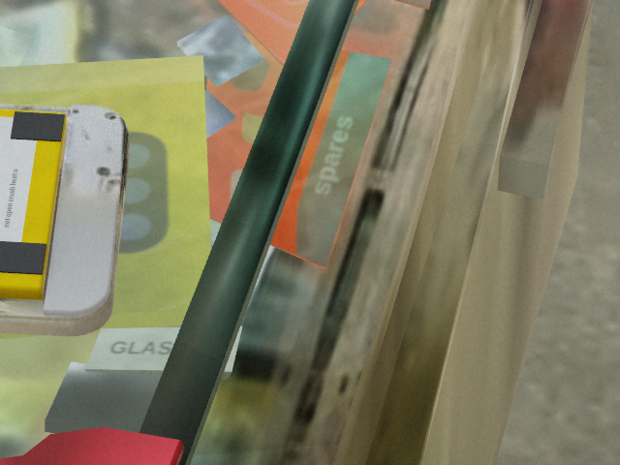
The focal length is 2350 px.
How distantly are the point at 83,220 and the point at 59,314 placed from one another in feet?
0.105

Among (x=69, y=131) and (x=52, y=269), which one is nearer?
(x=52, y=269)

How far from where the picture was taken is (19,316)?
543 millimetres

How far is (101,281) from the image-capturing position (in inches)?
21.69

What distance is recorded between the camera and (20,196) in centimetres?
57.0

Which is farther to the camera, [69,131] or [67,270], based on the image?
[69,131]

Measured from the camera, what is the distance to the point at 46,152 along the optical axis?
58.3 centimetres

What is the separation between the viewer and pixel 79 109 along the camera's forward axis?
597 millimetres

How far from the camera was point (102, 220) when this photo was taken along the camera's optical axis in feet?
1.860

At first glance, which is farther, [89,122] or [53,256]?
[89,122]

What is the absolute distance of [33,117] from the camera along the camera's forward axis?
0.592m

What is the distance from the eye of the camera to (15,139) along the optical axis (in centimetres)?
58.5

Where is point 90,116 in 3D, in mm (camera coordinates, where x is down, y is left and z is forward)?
(-29, 56, 596)

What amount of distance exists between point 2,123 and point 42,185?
0.026 meters

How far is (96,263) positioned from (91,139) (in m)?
0.046

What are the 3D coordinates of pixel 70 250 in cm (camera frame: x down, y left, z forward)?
(0.4, 5.7, 55.8)

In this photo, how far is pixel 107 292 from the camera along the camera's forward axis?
0.549m

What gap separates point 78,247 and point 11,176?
30 millimetres

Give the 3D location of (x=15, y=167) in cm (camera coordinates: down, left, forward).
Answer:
(-1.6, 7.3, 57.8)
